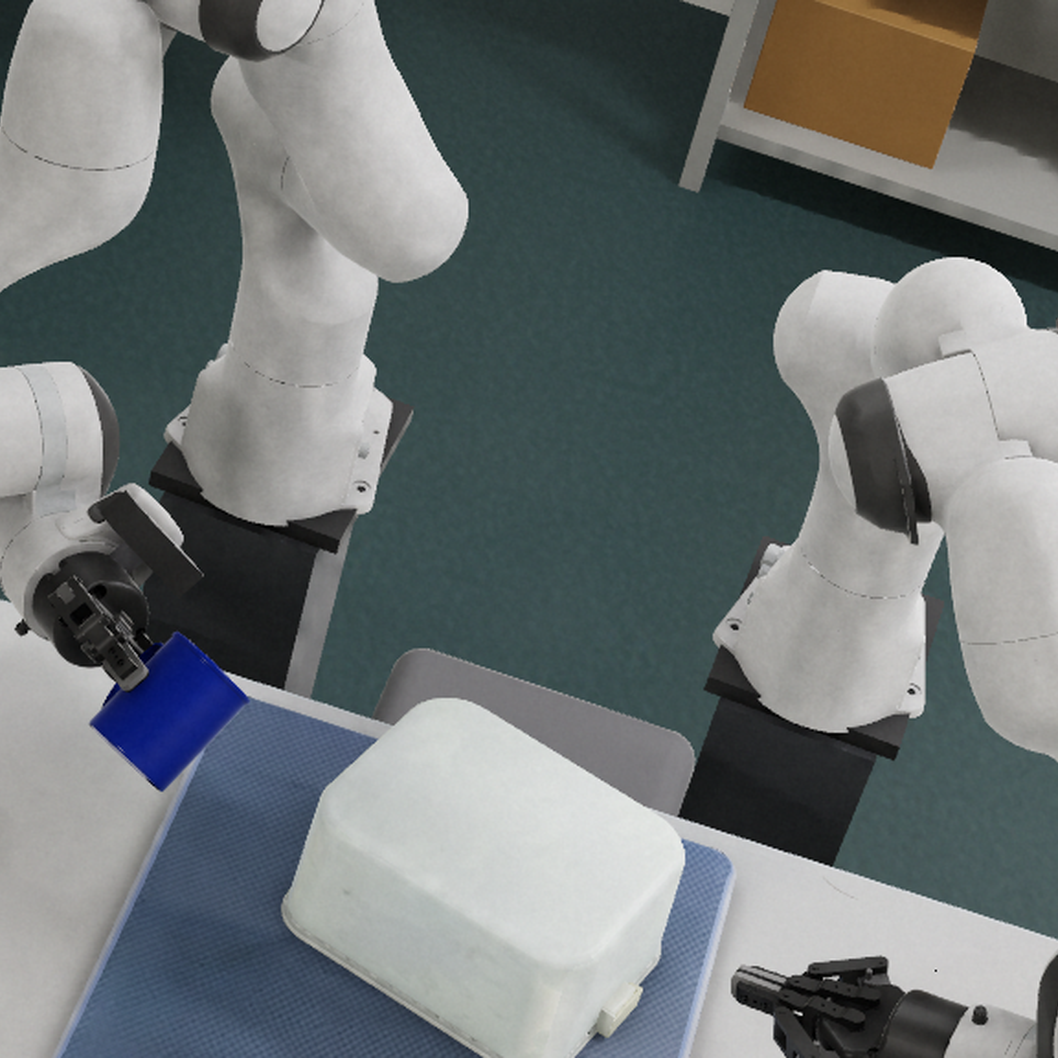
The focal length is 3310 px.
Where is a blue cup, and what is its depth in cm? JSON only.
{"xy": [173, 700], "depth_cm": 230.3}
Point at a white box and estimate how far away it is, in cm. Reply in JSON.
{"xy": [495, 899], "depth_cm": 235.0}
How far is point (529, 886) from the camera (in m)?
2.37
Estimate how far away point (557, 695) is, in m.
3.15
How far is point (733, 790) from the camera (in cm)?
282.3
